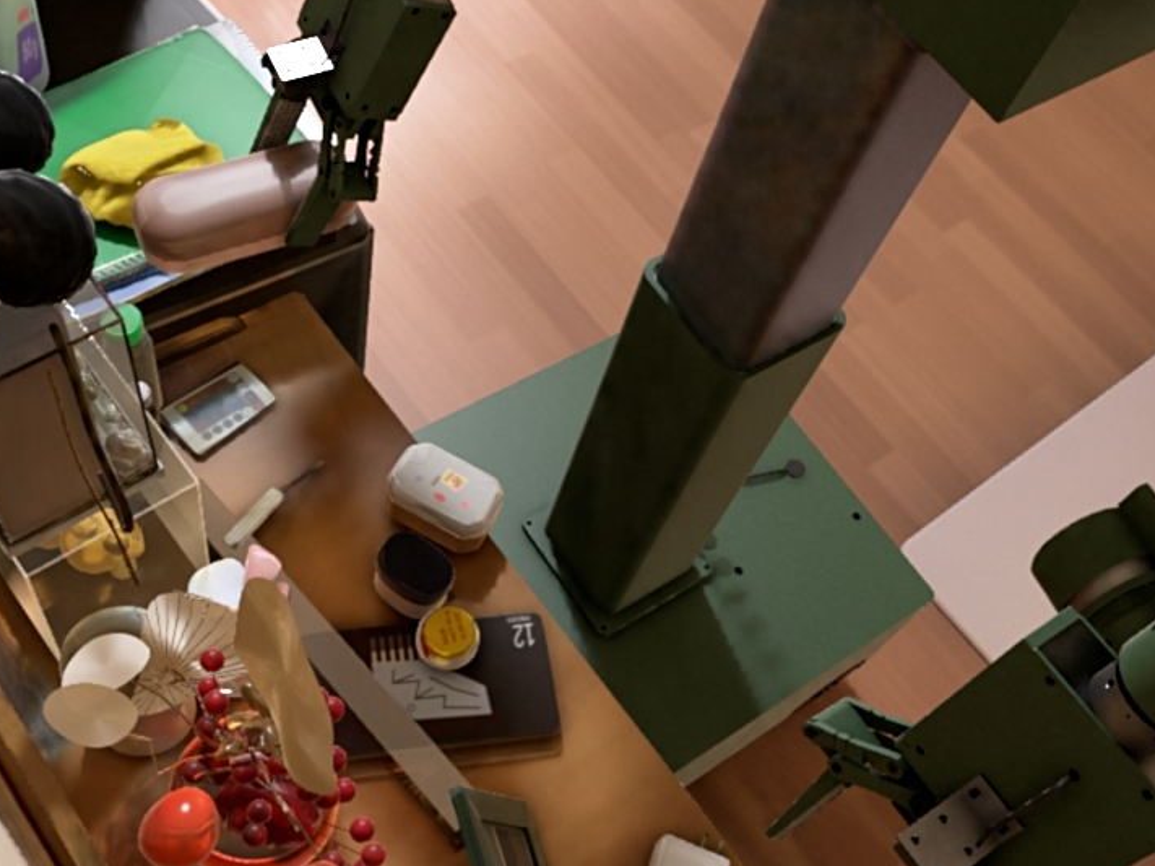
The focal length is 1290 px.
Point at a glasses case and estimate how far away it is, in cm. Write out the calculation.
Location: (234, 195)
Opposite edges: (221, 162), (245, 256)
Apparent size = sqrt((245 - 221)**2 + (256 - 162)**2) = 97 px
Real size ~ 6.9 cm
Distance = focal length * real size / apparent size = 1290 * 6.9 / 97 = 91.8 cm
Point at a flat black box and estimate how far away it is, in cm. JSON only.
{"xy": [468, 712], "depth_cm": 98.2}
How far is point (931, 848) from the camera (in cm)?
54.8
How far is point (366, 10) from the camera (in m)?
0.815
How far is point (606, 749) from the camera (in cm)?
100.2
